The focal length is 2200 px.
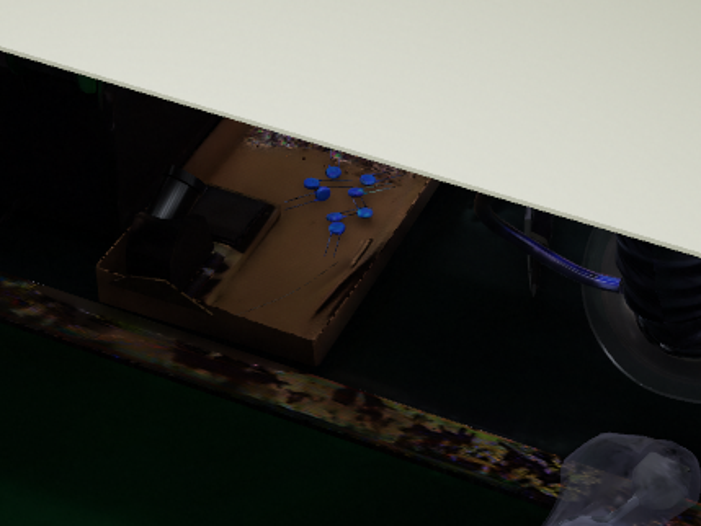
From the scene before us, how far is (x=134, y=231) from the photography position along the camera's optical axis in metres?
1.591

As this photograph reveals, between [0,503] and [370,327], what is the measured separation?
1.003 ft

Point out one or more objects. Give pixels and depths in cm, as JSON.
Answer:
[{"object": "brown cardboard tray", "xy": [276, 180], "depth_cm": 173.8}]

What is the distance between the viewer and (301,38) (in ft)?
2.721

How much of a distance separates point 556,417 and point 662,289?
0.227 metres

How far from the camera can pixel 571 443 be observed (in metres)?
1.521

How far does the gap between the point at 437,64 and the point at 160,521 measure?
2.330 feet

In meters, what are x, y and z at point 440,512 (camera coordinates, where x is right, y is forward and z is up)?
(0.060, 1.476, -0.167)

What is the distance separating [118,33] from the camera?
0.830 metres

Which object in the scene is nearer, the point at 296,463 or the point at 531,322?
the point at 296,463

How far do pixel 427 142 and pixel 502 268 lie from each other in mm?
890

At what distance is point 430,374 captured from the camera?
1572 millimetres

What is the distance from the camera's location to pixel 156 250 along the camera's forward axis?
1586 mm

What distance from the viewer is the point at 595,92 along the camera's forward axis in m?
0.806

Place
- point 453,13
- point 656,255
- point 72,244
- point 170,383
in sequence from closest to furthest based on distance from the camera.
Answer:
1. point 453,13
2. point 656,255
3. point 170,383
4. point 72,244

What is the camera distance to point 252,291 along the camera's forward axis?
5.361 feet

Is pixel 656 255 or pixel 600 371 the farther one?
pixel 600 371

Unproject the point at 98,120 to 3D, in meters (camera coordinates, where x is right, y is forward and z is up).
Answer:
(-0.184, 1.607, 0.105)
